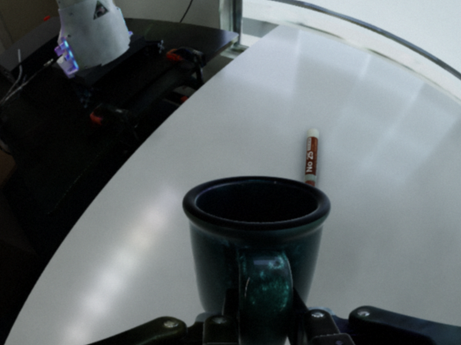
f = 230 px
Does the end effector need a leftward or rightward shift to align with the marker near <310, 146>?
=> Right
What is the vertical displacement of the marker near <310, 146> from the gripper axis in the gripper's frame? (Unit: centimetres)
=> Up: 13.9 centimeters
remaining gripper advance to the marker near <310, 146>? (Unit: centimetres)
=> 19.5 centimeters
